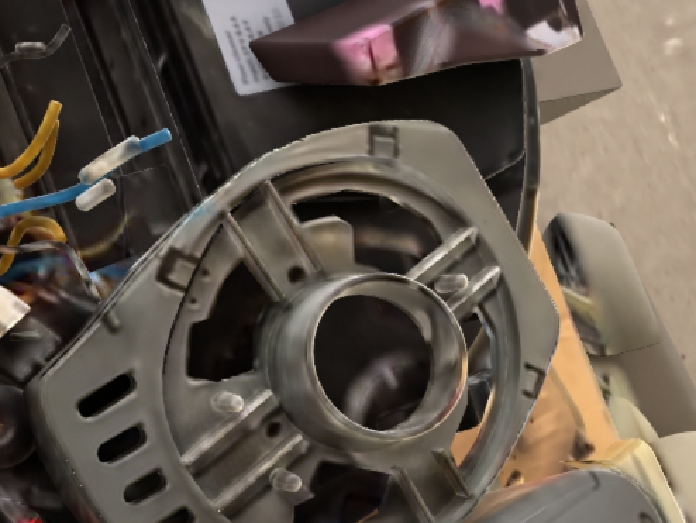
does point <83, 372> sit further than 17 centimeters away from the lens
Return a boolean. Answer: true
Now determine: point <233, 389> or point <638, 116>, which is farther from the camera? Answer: point <638, 116>
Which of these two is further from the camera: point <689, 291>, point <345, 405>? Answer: point <689, 291>
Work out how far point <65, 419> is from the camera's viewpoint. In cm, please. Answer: 23.6
